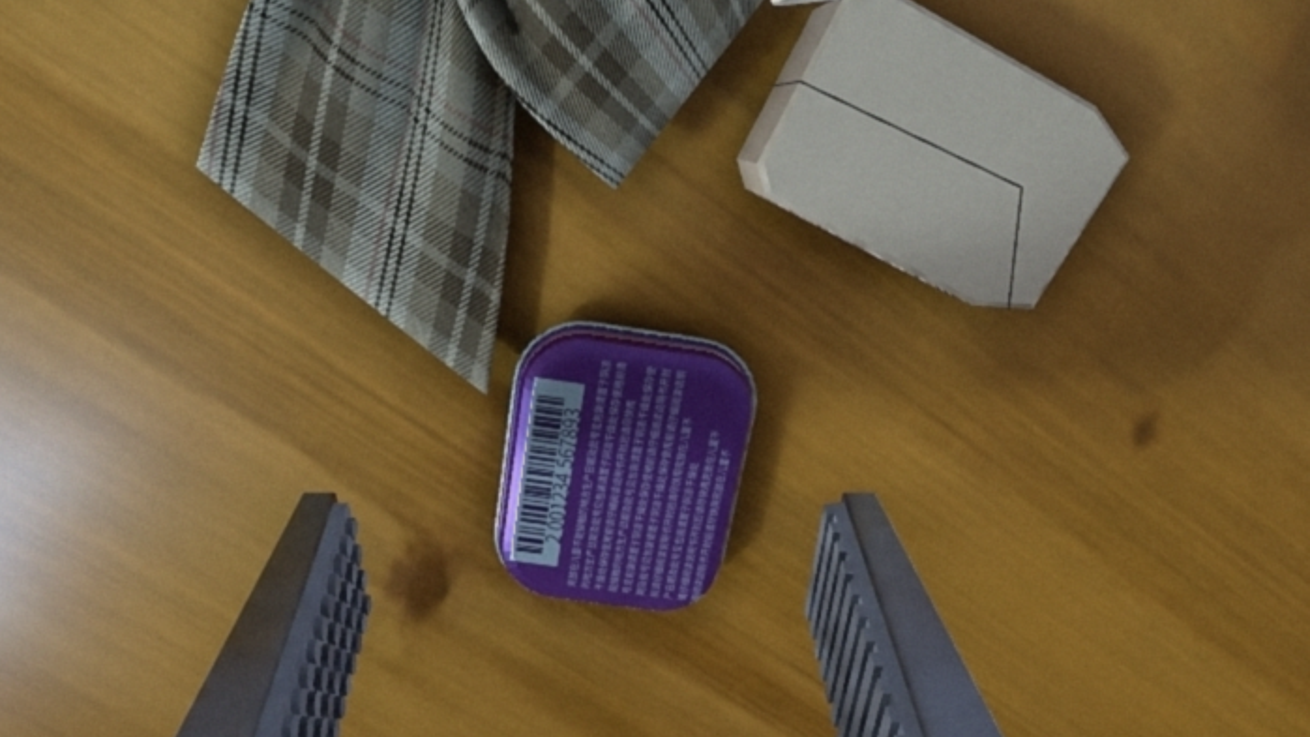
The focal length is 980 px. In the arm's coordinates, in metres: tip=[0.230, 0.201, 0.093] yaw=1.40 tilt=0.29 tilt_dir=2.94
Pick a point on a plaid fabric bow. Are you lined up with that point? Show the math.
Plaid fabric bow: pixel (388, 30)
Going straight down, the gripper lands at: (587, 456)
Gap right in the image ≈ -0.034 m
Gap up in the image ≈ 0.074 m
Image right, in the arm's axes = (cos(yaw), sin(yaw)) = (cos(1.40), sin(1.40)) = (0.170, 0.985)
Image up, in the arm's axes = (-sin(yaw), cos(yaw)) = (-0.985, 0.170)
Move = gap right * image right + gap up * image up = -0.034 * (0.170, 0.985) + 0.074 * (-0.985, 0.170) = (-0.079, -0.021) m
Target = tip + move = (0.230, 0.201) + (-0.079, -0.021) = (0.151, 0.180) m
Distance to move = sqrt((-0.079)^2 + (-0.021)^2) = 0.082 m
Lined up (within 0.02 m)? 0.082 >= 0.02, so no
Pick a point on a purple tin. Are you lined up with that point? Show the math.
Purple tin: pixel (608, 406)
Going straight down, the gripper lands at: (587, 456)
Gap right in the image ≈ 0.004 m
Gap up in the image ≈ 0.010 m
Image right, in the arm's axes = (cos(yaw), sin(yaw)) = (cos(1.40), sin(1.40)) = (0.170, 0.985)
Image up, in the arm's axes = (-sin(yaw), cos(yaw)) = (-0.985, 0.170)
Move = gap right * image right + gap up * image up = 0.004 * (0.170, 0.985) + 0.010 * (-0.985, 0.170) = (-0.009, 0.006) m
Target = tip + move = (0.230, 0.201) + (-0.009, 0.006) = (0.221, 0.207) m
Distance to move = sqrt((-0.009)^2 + 0.006^2) = 0.011 m
Lined up (within 0.02 m)? 0.011 < 0.02, so yes
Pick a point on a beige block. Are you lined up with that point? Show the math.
Beige block: pixel (876, 92)
Going straight down, the gripper lands at: (587, 456)
Gap right in the image ≈ 0.047 m
Gap up in the image ≈ 0.065 m
Image right, in the arm's axes = (cos(yaw), sin(yaw)) = (cos(1.40), sin(1.40)) = (0.170, 0.985)
Image up, in the arm's axes = (-sin(yaw), cos(yaw)) = (-0.985, 0.170)
Move = gap right * image right + gap up * image up = 0.047 * (0.170, 0.985) + 0.065 * (-0.985, 0.170) = (-0.056, 0.057) m
Target = tip + move = (0.230, 0.201) + (-0.056, 0.057) = (0.174, 0.258) m
Distance to move = sqrt((-0.056)^2 + 0.057^2) = 0.080 m
Lined up (within 0.02 m)? 0.080 >= 0.02, so no
